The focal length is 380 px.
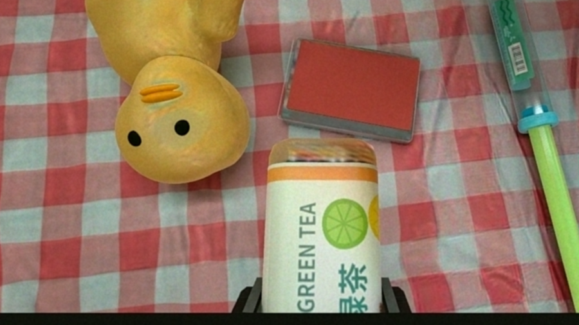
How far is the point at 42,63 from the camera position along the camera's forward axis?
15.43 inches

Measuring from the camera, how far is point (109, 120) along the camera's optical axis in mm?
373

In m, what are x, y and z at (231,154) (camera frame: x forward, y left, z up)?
(0.290, 0.041, 0.006)

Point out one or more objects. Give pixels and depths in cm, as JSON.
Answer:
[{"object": "long toy", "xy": [540, 111], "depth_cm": 30.5}, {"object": "tea bottle", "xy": [328, 184], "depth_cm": 18.9}, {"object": "yellow duck toy", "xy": [166, 61], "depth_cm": 26.7}]

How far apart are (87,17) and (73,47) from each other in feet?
0.11

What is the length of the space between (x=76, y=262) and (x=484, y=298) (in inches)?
13.70

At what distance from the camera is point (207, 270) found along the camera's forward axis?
13.26 inches

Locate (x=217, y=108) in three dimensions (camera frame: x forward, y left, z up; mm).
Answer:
(268, 48, 37)

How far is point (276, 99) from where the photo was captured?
1.187 ft

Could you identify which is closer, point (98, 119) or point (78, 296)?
point (78, 296)

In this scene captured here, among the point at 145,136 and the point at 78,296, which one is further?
the point at 78,296

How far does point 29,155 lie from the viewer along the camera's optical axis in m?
0.37

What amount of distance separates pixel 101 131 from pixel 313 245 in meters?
0.27

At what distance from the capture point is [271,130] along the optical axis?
356 mm

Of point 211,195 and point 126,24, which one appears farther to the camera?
point 211,195

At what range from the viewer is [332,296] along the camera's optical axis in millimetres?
175

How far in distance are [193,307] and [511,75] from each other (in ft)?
1.13

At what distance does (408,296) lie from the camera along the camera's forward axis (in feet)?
1.03
